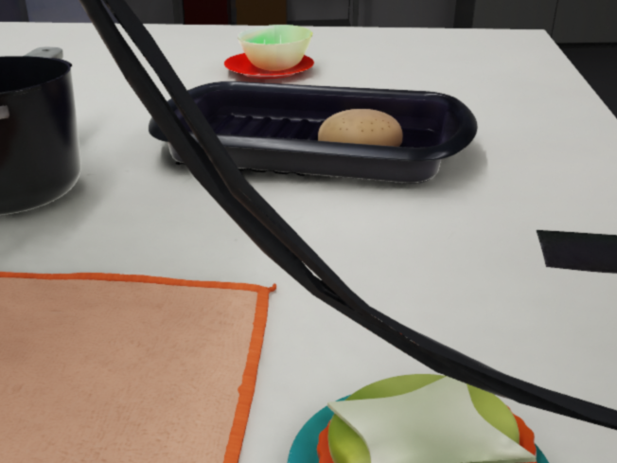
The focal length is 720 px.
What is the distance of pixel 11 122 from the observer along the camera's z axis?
1.472ft

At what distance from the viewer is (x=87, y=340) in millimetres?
352

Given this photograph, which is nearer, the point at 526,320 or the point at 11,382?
the point at 11,382

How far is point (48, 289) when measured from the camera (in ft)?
1.283

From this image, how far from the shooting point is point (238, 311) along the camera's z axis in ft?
1.231

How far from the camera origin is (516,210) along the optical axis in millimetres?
494

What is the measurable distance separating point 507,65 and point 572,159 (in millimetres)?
285

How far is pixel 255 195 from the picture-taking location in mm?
174

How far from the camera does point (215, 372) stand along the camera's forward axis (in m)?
0.329

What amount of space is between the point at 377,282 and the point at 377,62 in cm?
49.1

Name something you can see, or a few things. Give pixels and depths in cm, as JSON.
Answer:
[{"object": "black pot", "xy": [29, 154], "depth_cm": 46.4}, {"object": "small bowl", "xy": [273, 46], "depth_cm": 75.9}, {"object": "pale square slice", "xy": [445, 432], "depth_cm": 24.9}]

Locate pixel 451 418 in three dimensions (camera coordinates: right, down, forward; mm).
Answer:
(51, 67, 255)

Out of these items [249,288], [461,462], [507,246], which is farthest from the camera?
[507,246]

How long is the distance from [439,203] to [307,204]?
0.092 metres

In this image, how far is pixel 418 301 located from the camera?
0.391m

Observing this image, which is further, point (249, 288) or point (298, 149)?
point (298, 149)

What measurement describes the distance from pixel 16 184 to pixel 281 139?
0.609ft

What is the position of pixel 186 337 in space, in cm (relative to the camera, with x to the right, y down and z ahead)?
(-6.1, 5.3, 35.5)
